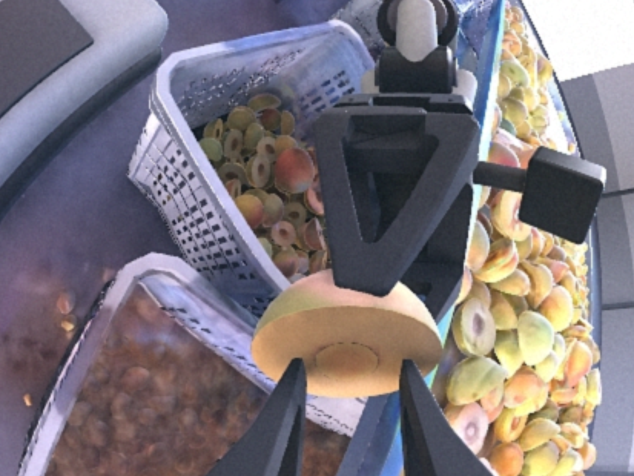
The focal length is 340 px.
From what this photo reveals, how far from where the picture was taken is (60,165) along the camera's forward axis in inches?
17.00

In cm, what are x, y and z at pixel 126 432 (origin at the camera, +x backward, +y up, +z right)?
(-31.7, -22.3, -23.2)

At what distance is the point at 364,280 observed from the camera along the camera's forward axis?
0.089 metres

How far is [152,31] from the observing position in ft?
1.248

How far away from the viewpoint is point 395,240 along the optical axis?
95 mm

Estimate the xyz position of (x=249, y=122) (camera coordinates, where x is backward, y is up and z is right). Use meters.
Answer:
(-0.559, 0.198, -0.119)

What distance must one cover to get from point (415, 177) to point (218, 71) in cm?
31.8

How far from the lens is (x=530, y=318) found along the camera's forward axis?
0.325 metres

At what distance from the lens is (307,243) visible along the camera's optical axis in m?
0.595

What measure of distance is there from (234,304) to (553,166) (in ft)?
0.906

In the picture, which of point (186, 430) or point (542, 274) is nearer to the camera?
point (542, 274)

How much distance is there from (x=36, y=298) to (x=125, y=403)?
228mm

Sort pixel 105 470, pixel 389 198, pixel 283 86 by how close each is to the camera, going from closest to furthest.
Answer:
pixel 389 198, pixel 105 470, pixel 283 86

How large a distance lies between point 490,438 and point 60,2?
2.662ft

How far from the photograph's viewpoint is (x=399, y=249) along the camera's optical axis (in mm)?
93

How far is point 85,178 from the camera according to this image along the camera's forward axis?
1.505ft

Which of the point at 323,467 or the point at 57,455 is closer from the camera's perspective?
the point at 57,455
